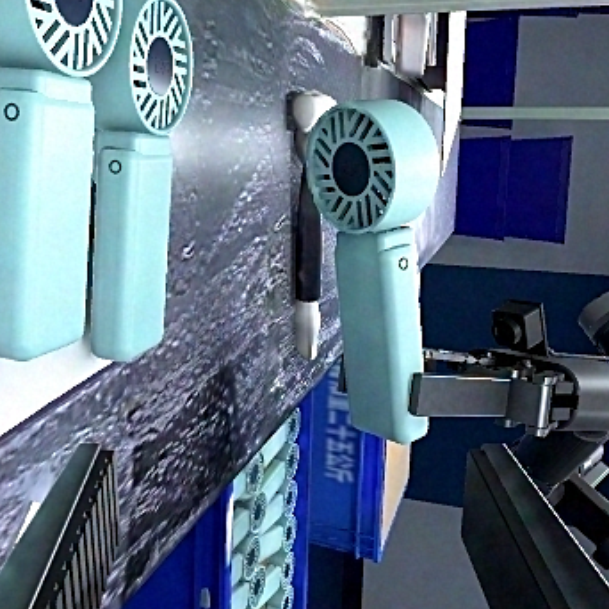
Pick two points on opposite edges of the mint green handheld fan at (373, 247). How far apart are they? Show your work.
Physical size ≈ 17.4 cm
Endpoints: (373, 99), (373, 434)
Apparent size = 434 - 99 = 335 px
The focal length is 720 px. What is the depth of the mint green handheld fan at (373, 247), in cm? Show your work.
Depth = focal length * physical size / apparent size = 720 * 17.4 / 335 = 37.4 cm
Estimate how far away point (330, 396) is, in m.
1.53
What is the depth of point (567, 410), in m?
0.42
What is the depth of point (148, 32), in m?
0.33
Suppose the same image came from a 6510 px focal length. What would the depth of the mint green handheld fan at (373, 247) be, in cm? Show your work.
Depth = focal length * physical size / apparent size = 6510 * 17.4 / 335 = 338.1 cm
